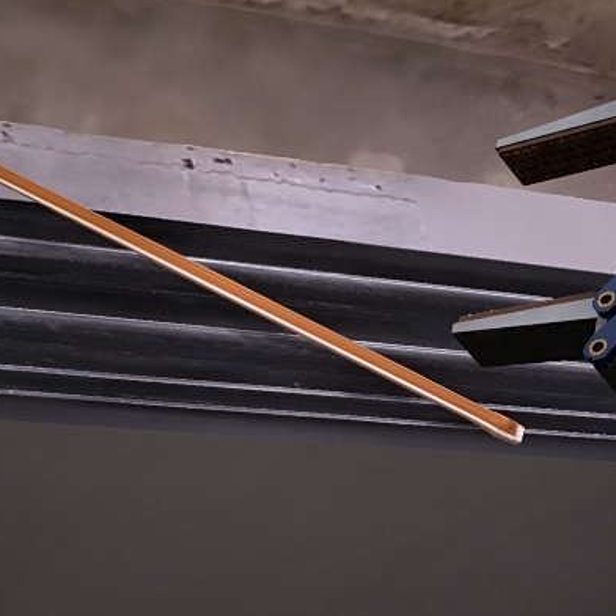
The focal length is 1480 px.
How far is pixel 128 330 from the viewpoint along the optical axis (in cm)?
57.6

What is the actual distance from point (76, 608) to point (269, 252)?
300 millimetres

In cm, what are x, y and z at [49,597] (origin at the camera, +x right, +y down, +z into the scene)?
(-14.0, 15.7, 80.4)

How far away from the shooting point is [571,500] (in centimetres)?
72.7

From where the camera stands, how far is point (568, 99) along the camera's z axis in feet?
7.28

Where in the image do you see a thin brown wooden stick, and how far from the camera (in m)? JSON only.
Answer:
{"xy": [497, 425], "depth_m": 0.622}

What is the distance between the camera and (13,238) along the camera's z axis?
573mm

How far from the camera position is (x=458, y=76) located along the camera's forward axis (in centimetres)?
215.0

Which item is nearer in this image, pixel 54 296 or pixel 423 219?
pixel 54 296

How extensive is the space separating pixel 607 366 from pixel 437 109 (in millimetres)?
1675

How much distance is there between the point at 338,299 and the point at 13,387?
152mm

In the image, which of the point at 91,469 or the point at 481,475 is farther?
the point at 481,475

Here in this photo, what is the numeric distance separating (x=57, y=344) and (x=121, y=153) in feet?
0.35

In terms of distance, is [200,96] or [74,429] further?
[200,96]

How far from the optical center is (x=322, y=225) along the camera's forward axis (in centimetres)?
66.5

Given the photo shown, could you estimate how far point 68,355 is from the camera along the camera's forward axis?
0.58 meters

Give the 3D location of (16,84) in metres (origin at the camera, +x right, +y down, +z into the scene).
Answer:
(-0.365, -0.280, 1.840)

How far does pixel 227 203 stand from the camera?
2.136ft
